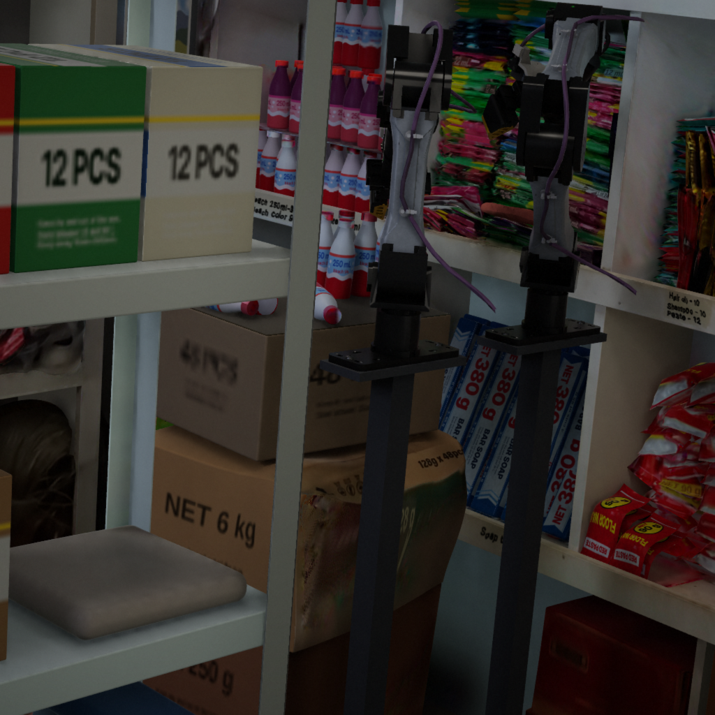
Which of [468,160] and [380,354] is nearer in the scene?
[380,354]

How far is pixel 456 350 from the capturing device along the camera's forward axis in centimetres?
246.8

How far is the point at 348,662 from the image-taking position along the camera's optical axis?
2543mm

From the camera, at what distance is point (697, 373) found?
2953 mm

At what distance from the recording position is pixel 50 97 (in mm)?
1585

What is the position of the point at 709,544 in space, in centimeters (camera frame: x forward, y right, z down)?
(296.3, 59.9, 31.9)

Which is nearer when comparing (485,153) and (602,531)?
(602,531)

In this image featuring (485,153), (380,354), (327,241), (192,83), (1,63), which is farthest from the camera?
(485,153)

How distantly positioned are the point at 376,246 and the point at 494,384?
0.550 metres

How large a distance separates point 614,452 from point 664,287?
1.163ft

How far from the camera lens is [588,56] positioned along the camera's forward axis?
251.1 cm

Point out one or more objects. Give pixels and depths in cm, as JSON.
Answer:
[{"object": "red plastic packet", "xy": [707, 385], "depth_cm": 290.4}, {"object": "bleach bottle", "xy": [341, 251], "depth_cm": 283.6}]

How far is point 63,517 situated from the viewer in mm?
3959

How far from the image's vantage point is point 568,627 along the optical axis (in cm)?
300.7

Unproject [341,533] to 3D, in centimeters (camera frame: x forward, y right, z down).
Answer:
(261.4, -2.5, 26.4)

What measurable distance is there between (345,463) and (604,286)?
53.2 cm

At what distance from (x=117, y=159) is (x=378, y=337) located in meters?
0.817

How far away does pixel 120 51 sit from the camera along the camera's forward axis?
179.9 cm
